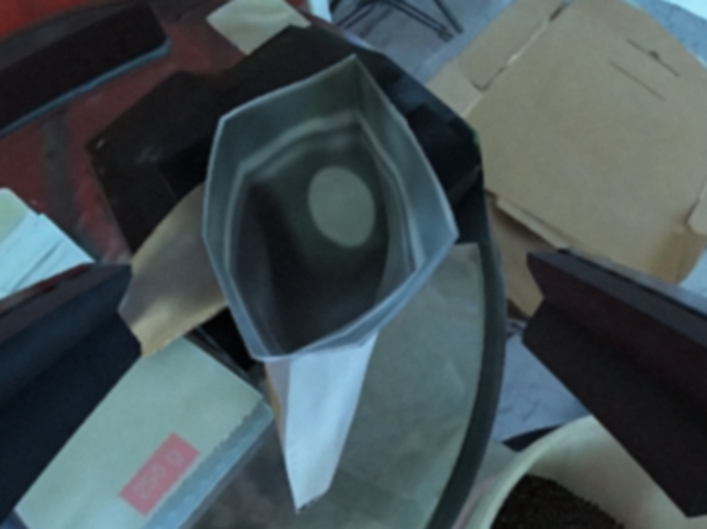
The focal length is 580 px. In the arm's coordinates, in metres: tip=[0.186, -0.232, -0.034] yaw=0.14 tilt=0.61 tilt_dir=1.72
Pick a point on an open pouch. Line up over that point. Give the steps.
Open pouch: at (306, 294)
Going straight down, the gripper lands at: (332, 333)
Offset right in the image ≈ -0.010 m
Offset up in the image ≈ 0.033 m
Image right, in the arm's axes = (cos(yaw), sin(yaw)) = (cos(0.14), sin(0.14)) = (0.990, 0.140)
Image up, in the arm's axes = (-sin(yaw), cos(yaw)) = (-0.140, 0.990)
Move = offset right × image right + offset up × image up = -0.010 × (0.990, 0.140) + 0.033 × (-0.140, 0.990) = (-0.015, 0.031) m
Target = tip + move = (0.186, -0.232) + (-0.015, 0.031) = (0.171, -0.201) m
Length of the move = √((-0.015)² + 0.031²) = 0.034 m
Lined up before the move (within 0.02 m)? 0.034 ≥ 0.02, so no
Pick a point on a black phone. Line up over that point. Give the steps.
Black phone: at (79, 57)
Going straight down, the gripper lands at: (332, 333)
Offset right in the image ≈ -0.201 m
Offset up in the image ≈ 0.300 m
Image right, in the arm's axes = (cos(yaw), sin(yaw)) = (cos(0.14), sin(0.14)) = (0.990, 0.140)
Image up, in the arm's axes = (-sin(yaw), cos(yaw)) = (-0.140, 0.990)
Move = offset right × image right + offset up × image up = -0.201 × (0.990, 0.140) + 0.300 × (-0.140, 0.990) = (-0.241, 0.269) m
Target = tip + move = (0.186, -0.232) + (-0.241, 0.269) = (-0.055, 0.037) m
Length of the move = √((-0.241)² + 0.269²) = 0.361 m
Lined up before the move (within 0.02 m)? 0.361 ≥ 0.02, so no
